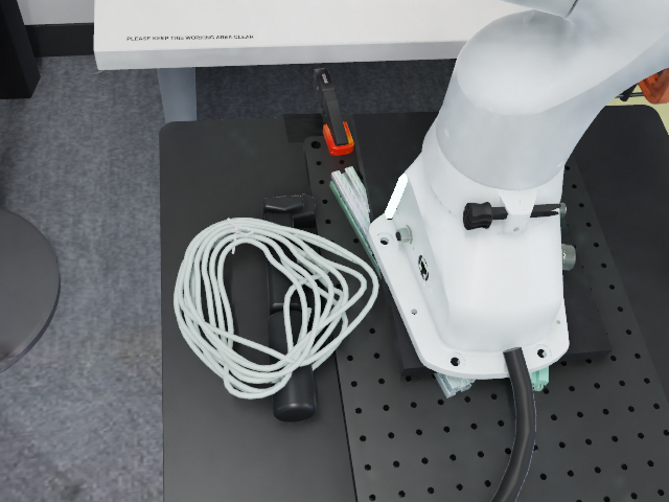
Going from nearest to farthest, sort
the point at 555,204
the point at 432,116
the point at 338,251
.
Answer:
the point at 555,204 → the point at 338,251 → the point at 432,116

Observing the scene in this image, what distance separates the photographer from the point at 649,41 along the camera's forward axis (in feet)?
1.452

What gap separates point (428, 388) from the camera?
2.225 feet

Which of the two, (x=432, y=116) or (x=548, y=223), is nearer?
(x=548, y=223)

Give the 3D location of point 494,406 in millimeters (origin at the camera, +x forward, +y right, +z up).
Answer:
(675, 146, -141)

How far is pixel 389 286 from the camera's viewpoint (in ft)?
2.250

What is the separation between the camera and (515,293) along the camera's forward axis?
2.011ft

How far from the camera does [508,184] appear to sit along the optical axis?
1.897ft

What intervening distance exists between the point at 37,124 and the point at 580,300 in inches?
57.37

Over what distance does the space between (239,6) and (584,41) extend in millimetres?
609

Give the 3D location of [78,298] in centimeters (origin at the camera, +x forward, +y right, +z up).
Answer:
(153.2, -52.9, -9.8)

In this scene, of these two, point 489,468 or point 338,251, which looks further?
point 338,251

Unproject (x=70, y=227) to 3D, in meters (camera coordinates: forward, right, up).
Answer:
(1.620, -0.577, 0.051)

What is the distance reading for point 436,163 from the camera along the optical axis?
2.001ft

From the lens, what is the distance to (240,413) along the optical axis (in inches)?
26.09

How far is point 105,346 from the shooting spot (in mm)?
1482

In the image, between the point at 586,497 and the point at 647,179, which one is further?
the point at 647,179

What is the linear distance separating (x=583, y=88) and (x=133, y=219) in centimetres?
131.6

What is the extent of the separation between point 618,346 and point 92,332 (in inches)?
42.99

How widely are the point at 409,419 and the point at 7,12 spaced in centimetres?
139.4

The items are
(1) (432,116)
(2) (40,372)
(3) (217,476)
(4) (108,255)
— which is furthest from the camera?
(4) (108,255)

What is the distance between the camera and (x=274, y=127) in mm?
839

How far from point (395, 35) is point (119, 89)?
1.073 meters
